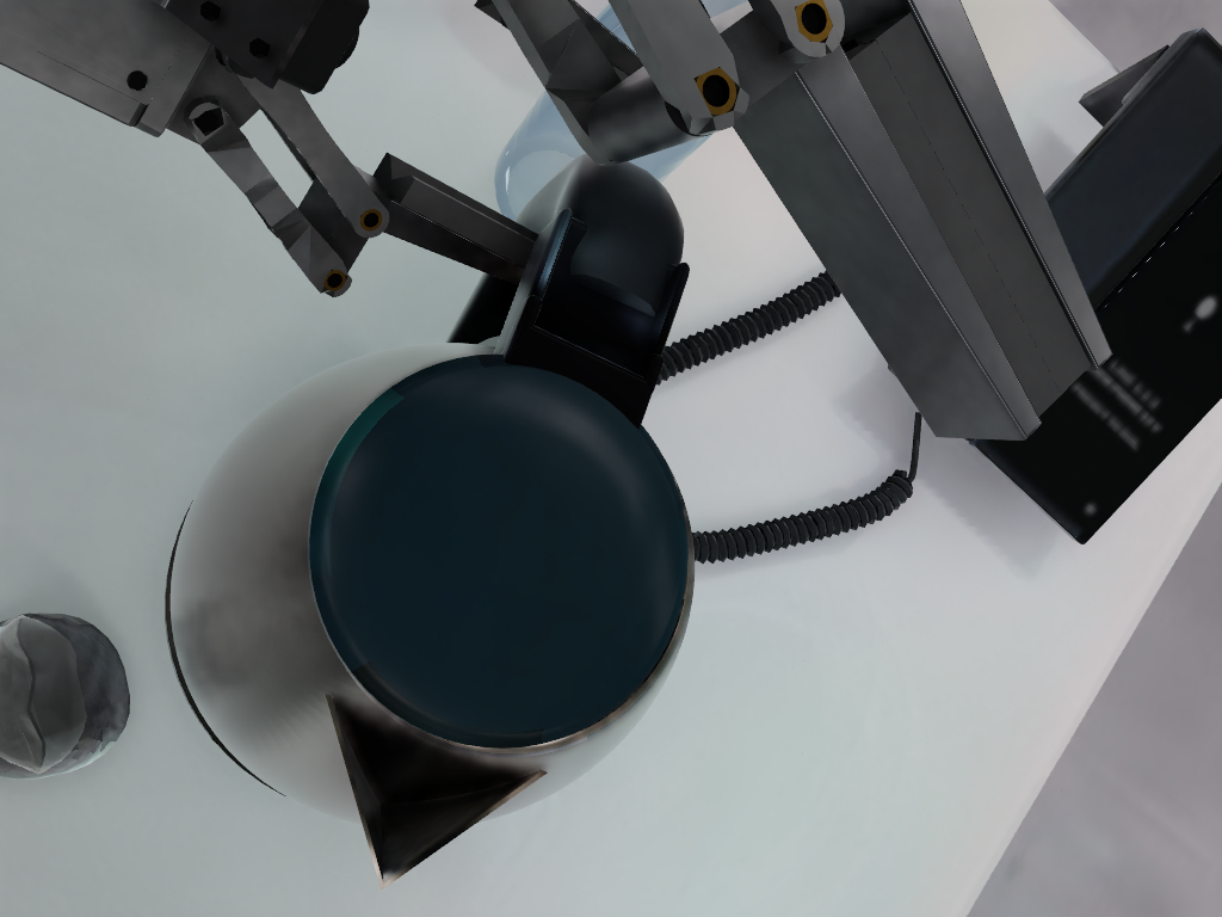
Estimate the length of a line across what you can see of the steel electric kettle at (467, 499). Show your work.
Physical size: about 12.5 cm
Endpoints: (353, 358), (643, 717)
Size in pixels = sqrt((643 - 353)^2 + (717 - 358)^2) = 461 px
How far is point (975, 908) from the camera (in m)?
1.457
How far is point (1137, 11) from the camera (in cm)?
170.9
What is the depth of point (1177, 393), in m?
0.607
